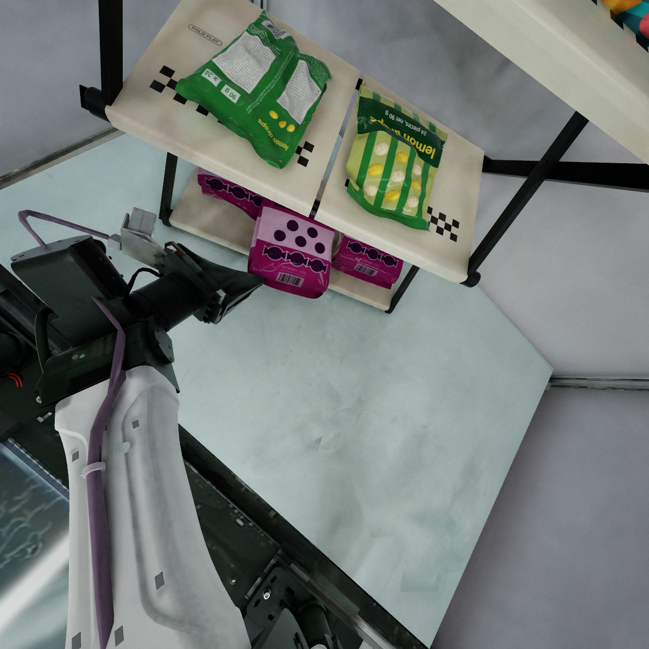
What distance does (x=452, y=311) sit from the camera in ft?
2.076

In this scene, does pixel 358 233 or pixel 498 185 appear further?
pixel 498 185

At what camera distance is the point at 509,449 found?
23.77 inches

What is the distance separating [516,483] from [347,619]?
481 mm

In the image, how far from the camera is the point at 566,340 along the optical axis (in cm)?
62.9

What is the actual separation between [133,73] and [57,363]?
1.016 feet

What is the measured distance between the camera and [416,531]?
497 millimetres

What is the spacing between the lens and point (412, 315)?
0.595 metres

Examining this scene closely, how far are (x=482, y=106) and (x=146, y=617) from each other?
70.1cm

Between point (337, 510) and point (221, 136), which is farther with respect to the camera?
point (337, 510)

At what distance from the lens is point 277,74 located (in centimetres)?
28.1

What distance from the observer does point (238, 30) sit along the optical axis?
12.31 inches

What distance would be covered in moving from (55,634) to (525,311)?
3.424 feet

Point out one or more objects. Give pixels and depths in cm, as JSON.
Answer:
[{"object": "green candy bag", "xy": [390, 140], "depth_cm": 30.7}]

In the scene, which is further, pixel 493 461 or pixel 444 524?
pixel 493 461

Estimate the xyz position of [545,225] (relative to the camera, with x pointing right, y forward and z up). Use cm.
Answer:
(44.1, 49.1, 19.8)

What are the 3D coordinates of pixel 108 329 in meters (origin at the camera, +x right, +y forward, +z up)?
(-0.200, 0.228, -0.005)

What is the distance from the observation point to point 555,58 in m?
0.138
